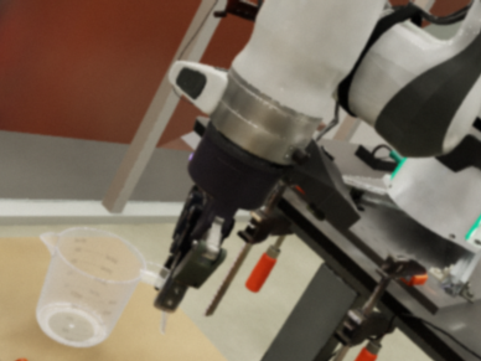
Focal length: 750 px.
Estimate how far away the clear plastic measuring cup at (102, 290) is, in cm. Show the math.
Actual size ≈ 10.1 cm
Endpoints: (100, 342), (105, 232)
Size in pixels = √((105 − 100)² + (342 − 232)²) = 110 px
Depth = focal length × actual size ÷ size in pixels = 750 × 10.1 ÷ 110 = 68.9 cm
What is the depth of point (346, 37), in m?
0.58
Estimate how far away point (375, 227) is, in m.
1.07
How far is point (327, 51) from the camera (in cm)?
57.6
